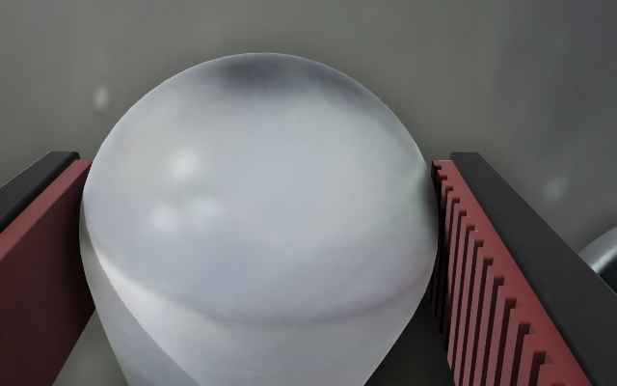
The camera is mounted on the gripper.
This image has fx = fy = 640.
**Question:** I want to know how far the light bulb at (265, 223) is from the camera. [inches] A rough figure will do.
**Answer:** 3 inches

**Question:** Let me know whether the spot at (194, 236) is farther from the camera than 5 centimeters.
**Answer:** yes

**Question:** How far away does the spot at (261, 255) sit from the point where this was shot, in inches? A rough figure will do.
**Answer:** 3 inches

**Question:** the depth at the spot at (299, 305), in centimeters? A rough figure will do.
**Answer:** 7 centimeters

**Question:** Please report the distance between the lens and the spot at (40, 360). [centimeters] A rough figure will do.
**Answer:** 8 centimeters

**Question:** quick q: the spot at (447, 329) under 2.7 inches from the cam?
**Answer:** no

